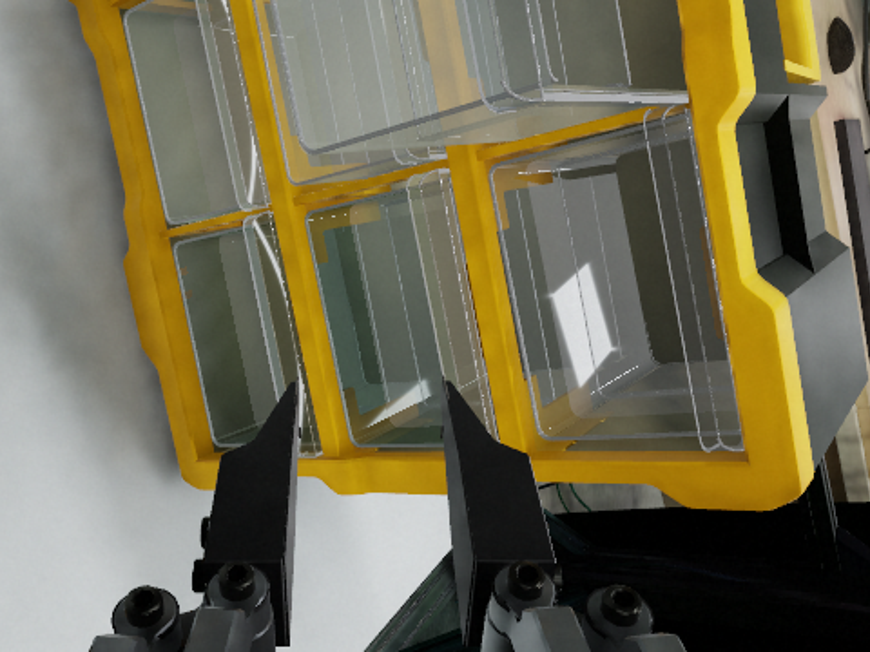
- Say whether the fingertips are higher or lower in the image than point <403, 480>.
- In the image, the fingertips appear higher than point <403, 480>.
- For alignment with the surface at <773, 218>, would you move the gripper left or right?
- right
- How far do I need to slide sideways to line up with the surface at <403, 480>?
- 2.1 cm right to line up with the surface at <403, 480>.
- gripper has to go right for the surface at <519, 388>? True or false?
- true
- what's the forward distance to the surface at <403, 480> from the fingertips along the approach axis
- The surface at <403, 480> is 13.2 cm ahead.
